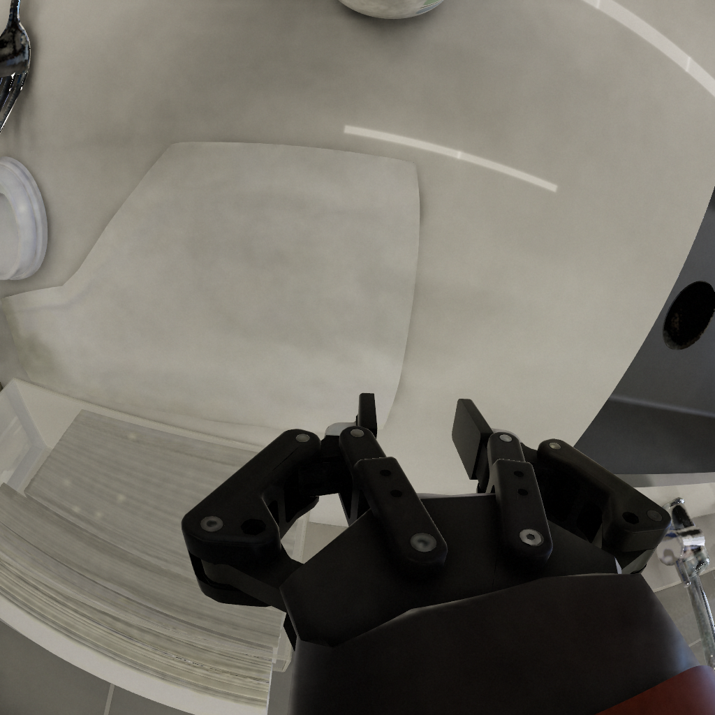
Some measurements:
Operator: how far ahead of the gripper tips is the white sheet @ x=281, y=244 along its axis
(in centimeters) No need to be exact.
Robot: Still 3 centimeters.
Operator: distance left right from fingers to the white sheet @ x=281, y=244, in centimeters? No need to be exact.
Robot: Probably 7 centimeters left.
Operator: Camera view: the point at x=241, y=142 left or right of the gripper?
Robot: Left, judging by the image.
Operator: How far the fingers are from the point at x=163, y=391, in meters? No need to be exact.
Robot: I'd put it at 0.18 meters.
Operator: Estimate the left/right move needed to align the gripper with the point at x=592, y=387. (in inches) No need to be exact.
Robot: From here, 6 inches right.
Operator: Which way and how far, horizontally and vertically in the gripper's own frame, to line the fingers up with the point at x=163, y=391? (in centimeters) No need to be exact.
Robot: The gripper should go 17 centimeters left and 2 centimeters down.
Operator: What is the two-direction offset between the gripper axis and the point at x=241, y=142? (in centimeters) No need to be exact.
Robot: In the gripper frame, pointing the fingers straight at the point at x=241, y=142 calls for a shift of 8 centimeters left and 13 centimeters up.
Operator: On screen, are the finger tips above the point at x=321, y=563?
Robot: Yes.
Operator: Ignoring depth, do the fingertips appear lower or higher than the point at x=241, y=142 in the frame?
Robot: The fingertips are lower in the frame.
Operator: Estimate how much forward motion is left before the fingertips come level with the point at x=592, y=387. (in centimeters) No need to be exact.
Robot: Around 6 centimeters forward.
